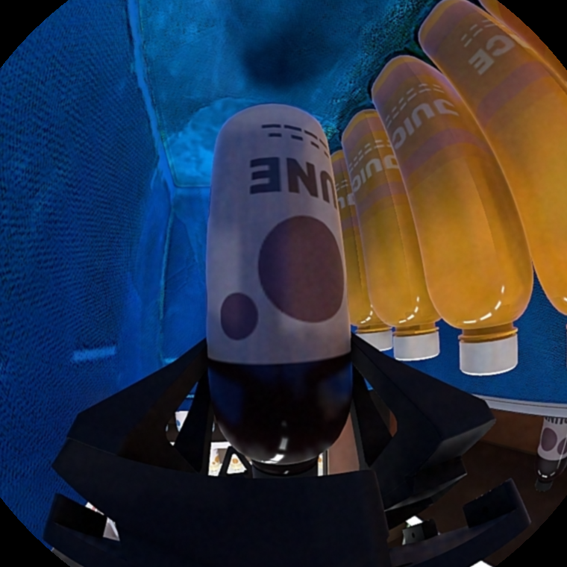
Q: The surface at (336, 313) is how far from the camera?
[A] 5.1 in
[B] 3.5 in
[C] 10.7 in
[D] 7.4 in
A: B
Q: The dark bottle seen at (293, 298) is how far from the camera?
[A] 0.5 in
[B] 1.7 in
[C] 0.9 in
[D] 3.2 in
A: D
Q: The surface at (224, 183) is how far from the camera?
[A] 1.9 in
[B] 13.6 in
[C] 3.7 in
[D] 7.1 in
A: C
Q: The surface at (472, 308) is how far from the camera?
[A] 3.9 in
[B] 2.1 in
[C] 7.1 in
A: A
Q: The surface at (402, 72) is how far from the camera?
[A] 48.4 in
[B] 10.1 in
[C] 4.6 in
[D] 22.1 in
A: C
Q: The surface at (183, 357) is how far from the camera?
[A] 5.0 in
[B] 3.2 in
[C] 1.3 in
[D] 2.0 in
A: B
